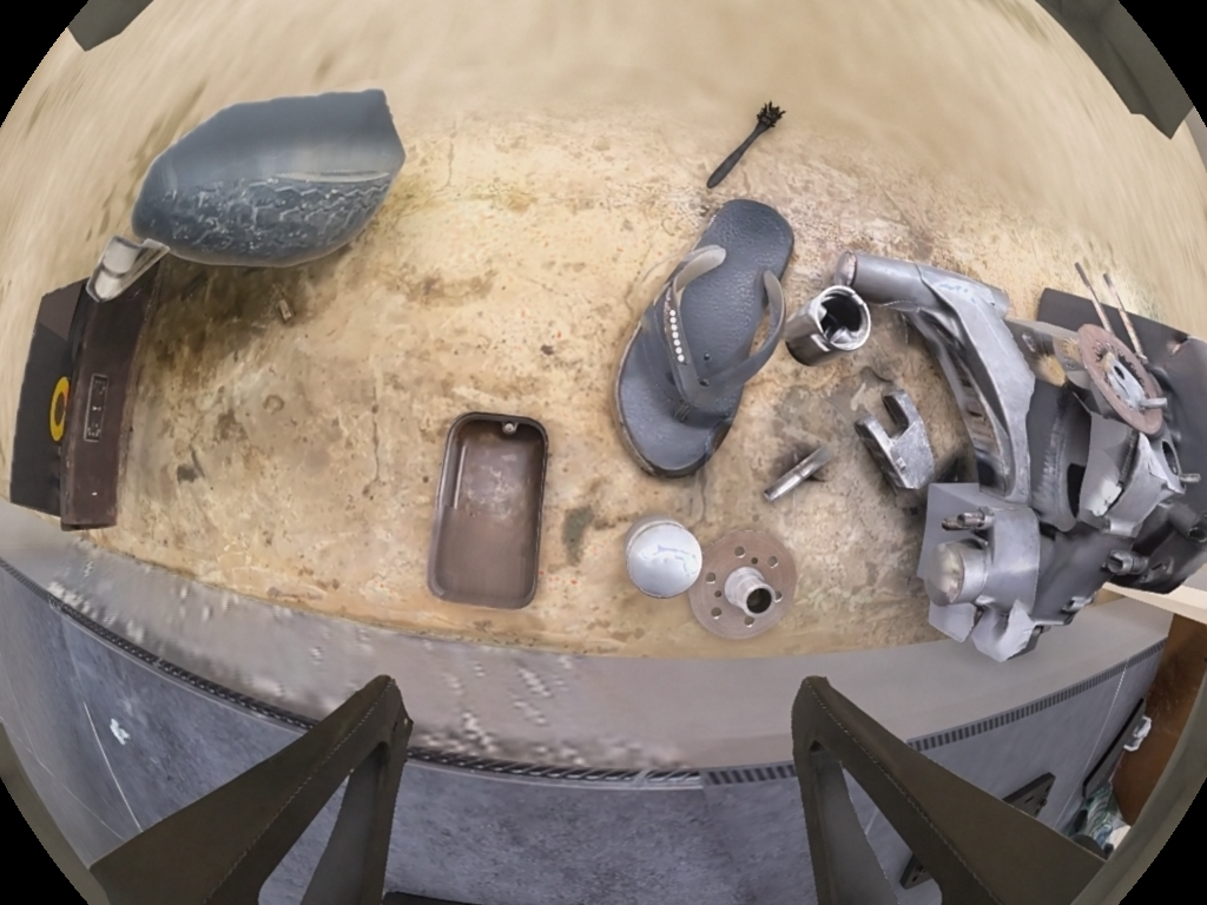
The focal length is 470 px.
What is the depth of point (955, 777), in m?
0.046
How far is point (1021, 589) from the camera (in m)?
0.296
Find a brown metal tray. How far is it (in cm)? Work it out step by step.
Pixel: (473, 495)
Opposite edges: (478, 606), (500, 413)
Size in pixels = √((500 - 478)² + (606 - 413)²) = 194 px
Real size ≈ 17.1 cm
Distance from the camera = focal length · real size / size in pixels = 470 · 17.1 / 194 = 41.4 cm
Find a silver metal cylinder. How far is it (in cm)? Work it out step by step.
Pixel: (663, 546)
Opposite edges: (633, 583), (687, 529)
Size in pixels = √((687 - 633)² + (583 - 529)²) = 76 px
Real size ≈ 5.7 cm
Distance from the camera = focal length · real size / size in pixels = 470 · 5.7 / 76 = 35.2 cm
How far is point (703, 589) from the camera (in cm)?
40.8
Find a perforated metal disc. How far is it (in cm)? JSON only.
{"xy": [731, 572], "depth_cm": 40.8}
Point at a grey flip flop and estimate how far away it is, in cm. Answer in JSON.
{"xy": [683, 404], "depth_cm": 38.0}
